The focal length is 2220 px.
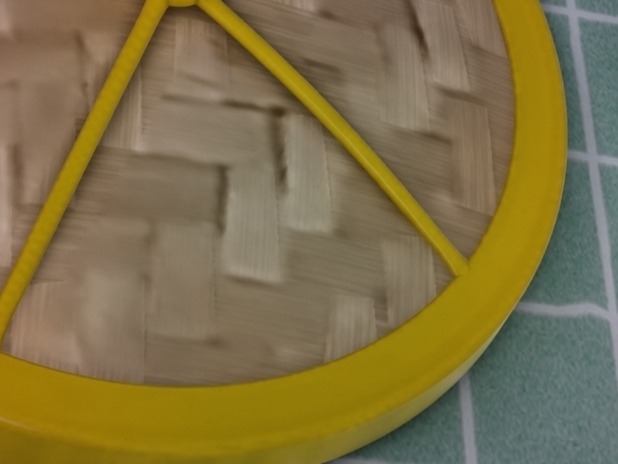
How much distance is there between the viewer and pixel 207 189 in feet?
1.55

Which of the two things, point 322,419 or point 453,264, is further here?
point 453,264

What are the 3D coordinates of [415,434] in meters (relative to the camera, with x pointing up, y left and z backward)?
(-0.044, -0.023, -0.490)

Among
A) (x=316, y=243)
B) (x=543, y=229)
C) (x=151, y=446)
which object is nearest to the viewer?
(x=151, y=446)

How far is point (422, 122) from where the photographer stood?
50.8 centimetres

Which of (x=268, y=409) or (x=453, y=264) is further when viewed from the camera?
(x=453, y=264)

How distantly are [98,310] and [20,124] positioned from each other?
4.4cm

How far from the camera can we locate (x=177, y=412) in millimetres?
453

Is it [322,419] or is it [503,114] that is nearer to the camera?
[322,419]

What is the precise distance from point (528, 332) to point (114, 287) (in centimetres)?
10.8

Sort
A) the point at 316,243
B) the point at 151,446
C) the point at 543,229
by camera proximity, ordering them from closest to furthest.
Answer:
the point at 151,446 → the point at 316,243 → the point at 543,229

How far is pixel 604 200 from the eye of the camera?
1.788ft

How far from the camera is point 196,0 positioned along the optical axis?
0.49 meters

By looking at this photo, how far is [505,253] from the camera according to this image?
50.3 centimetres

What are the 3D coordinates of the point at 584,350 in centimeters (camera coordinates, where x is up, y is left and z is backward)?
(-2.7, -6.4, -51.7)

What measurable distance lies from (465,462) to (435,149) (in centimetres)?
7.2

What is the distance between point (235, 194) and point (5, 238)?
0.168 ft

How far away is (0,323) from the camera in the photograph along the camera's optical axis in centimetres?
44.8

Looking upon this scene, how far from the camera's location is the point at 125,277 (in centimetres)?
46.0

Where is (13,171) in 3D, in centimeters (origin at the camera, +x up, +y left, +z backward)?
(1.3, 6.2, -46.2)

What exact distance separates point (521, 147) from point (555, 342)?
46 millimetres

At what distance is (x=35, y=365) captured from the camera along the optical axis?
44.8cm

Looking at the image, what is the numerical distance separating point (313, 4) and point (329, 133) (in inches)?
1.37
